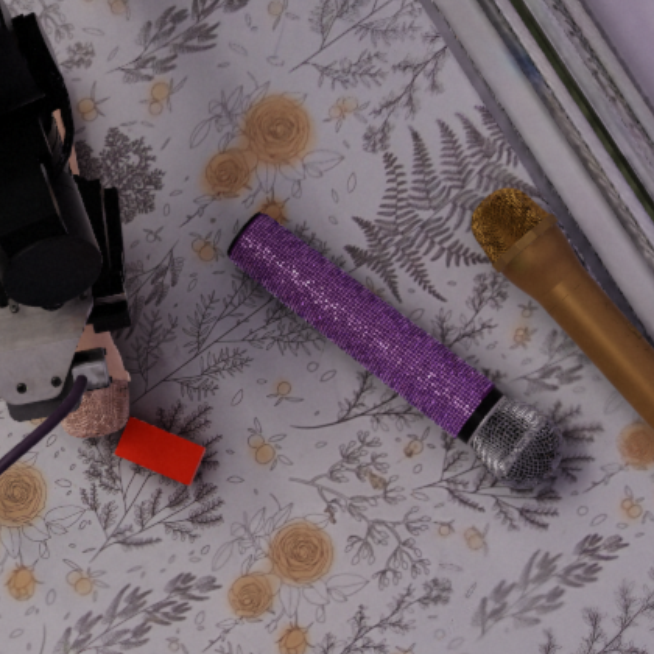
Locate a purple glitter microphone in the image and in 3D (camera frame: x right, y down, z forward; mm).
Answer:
(284, 259), at (-26, -42, 1881)

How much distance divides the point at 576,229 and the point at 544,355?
0.088 metres

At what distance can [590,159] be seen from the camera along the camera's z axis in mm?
1938

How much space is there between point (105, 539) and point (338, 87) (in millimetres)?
319

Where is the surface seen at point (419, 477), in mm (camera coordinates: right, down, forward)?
(58, 93, 1903)

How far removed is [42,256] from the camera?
166.9 cm

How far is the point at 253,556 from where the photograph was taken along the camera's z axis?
1.904 m

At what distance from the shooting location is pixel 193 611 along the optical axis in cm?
190.3

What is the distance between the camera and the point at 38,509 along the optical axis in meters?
1.914

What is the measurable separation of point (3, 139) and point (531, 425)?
38.2cm

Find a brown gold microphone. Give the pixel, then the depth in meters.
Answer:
(580,310), 1.867 meters

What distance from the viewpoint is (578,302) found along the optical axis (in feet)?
6.126

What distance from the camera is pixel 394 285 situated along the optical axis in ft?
6.281

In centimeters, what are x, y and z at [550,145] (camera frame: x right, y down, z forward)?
(14.1, -11.5, 193.1)

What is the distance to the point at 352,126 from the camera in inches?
75.79

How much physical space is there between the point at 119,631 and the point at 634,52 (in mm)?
482
